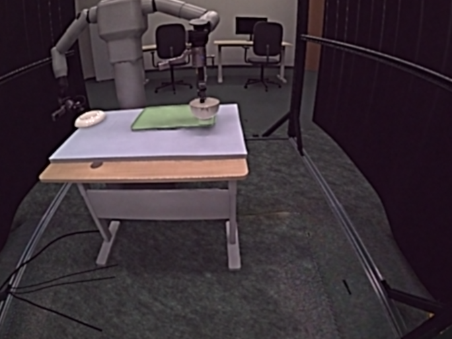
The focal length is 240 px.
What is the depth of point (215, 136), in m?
0.91
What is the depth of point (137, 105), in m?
1.27
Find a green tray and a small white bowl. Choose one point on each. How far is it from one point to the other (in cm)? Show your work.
Green tray: at (167, 114), depth ≈ 109.4 cm
Small white bowl: at (195, 105), depth ≈ 91.8 cm
Difference in the image plane ≈ 16.9 cm
Depth difference = 109.4 - 91.8 = 17.6 cm
Total distance = √(difference in the image plane² + depth difference²) = √(16.9² + 17.6²) = 24.4 cm
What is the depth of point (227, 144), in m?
0.86
